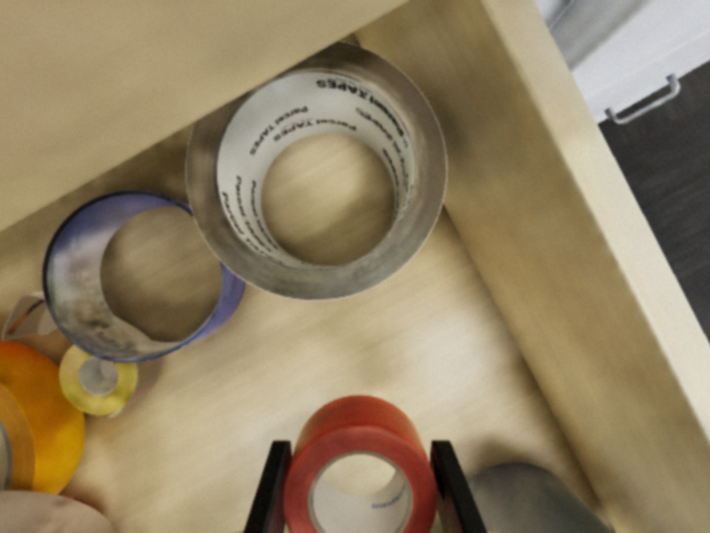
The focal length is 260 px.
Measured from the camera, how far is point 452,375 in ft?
0.49

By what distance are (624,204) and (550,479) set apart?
15.6cm

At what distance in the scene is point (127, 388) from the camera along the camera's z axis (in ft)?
0.45

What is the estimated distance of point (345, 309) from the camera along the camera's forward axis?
150 millimetres

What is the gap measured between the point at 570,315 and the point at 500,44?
0.295ft

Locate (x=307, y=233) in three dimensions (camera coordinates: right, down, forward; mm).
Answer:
(-28, -18, 149)

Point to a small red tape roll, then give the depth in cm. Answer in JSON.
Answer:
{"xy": [301, 505], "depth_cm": 8.7}

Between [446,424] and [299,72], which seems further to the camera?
[446,424]

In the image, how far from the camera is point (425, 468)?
87mm

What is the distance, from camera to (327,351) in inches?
5.92

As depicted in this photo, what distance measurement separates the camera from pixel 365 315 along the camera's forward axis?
15.0 cm

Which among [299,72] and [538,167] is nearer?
[538,167]

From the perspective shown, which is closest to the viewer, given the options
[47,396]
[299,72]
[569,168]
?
[569,168]

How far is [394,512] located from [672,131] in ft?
4.53

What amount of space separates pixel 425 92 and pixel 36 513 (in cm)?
26.5

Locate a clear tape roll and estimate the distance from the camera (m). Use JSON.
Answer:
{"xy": [241, 135], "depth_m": 0.110}

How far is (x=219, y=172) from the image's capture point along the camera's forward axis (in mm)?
102

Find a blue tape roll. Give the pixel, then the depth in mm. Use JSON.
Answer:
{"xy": [79, 321], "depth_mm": 128}

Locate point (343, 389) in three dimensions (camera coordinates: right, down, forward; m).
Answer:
(-0.007, 0.073, 0.151)

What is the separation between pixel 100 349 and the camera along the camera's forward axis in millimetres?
123
